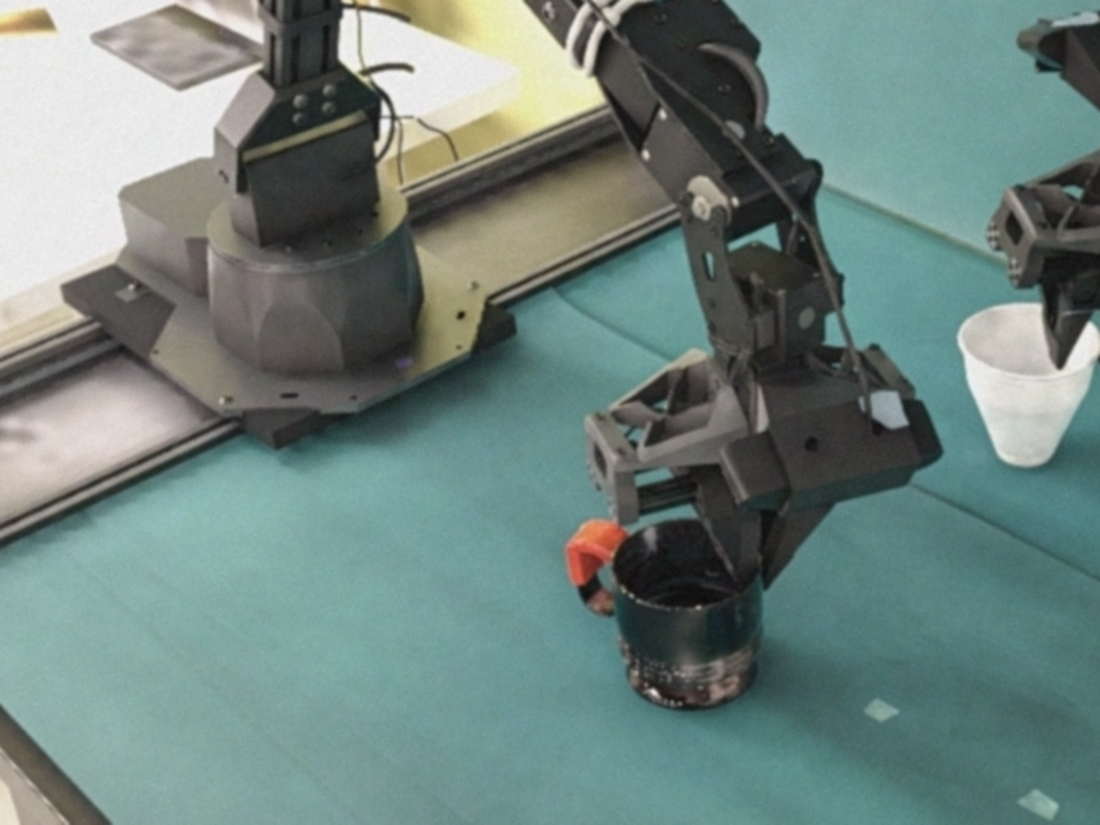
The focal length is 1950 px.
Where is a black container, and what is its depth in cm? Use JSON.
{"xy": [686, 649], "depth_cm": 92.4}
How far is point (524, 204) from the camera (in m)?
1.449
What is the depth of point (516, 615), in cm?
102.3
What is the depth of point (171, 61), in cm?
176.7
